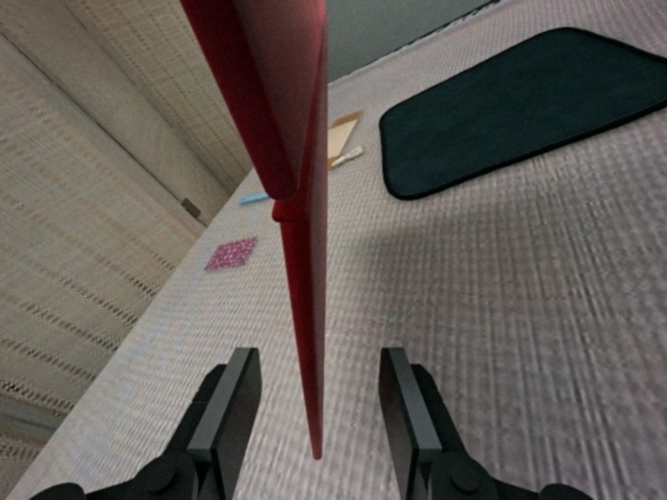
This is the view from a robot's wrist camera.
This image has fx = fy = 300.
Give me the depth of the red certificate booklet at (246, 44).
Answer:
30mm
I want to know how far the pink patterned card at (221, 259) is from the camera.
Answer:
486mm
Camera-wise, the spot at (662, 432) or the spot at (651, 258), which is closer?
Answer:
the spot at (662, 432)
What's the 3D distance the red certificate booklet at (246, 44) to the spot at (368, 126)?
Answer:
581mm
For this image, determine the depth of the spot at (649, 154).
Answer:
249mm
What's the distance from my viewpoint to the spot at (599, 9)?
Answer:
441mm
